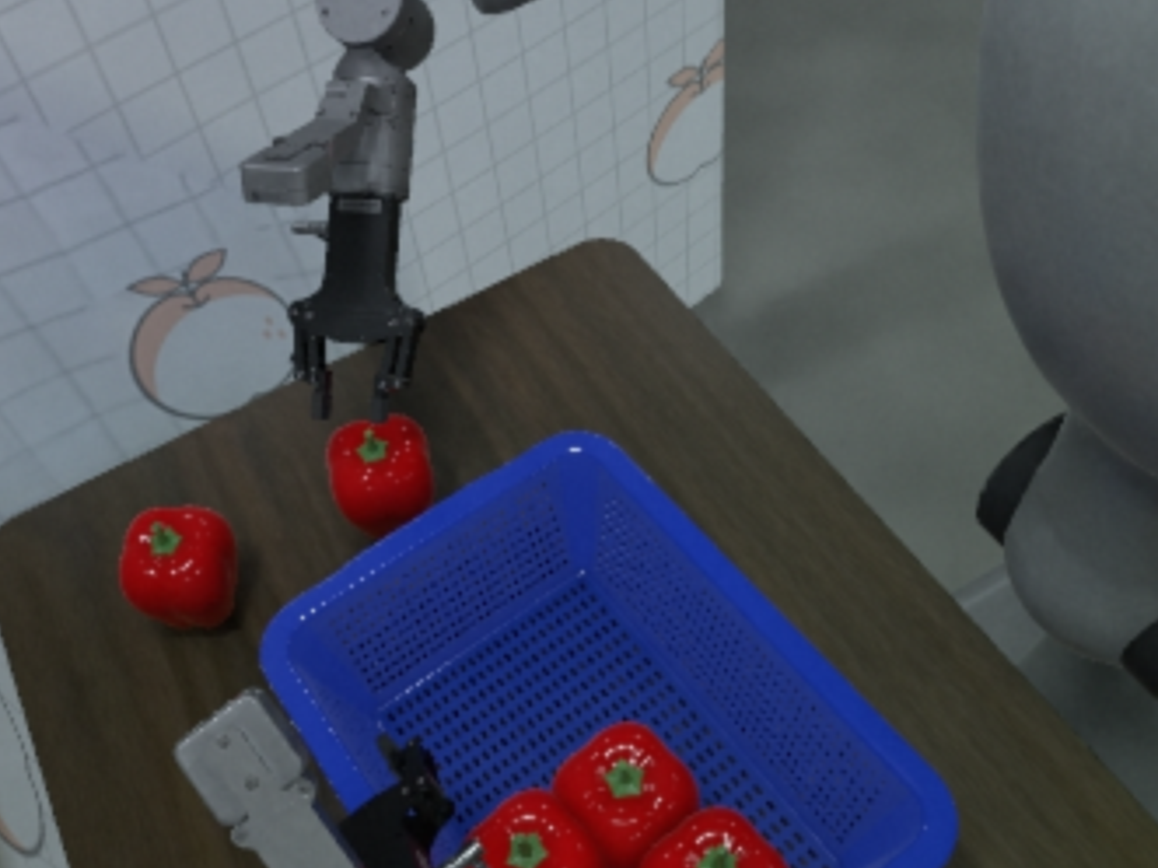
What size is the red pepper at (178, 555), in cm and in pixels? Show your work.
Physical size: about 8.4 cm
Edges: (178, 507), (178, 625)
Size in the image = 625 - 507 = 118 px
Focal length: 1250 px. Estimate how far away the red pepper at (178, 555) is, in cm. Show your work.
Depth = focal length * physical size / size in the image = 1250 * 8.4 / 118 = 89.0 cm
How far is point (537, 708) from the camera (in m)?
0.832
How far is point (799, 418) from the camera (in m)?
1.862
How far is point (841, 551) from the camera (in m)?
0.884
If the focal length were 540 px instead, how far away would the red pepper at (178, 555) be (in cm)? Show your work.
Depth = focal length * physical size / size in the image = 540 * 8.4 / 118 = 38.4 cm
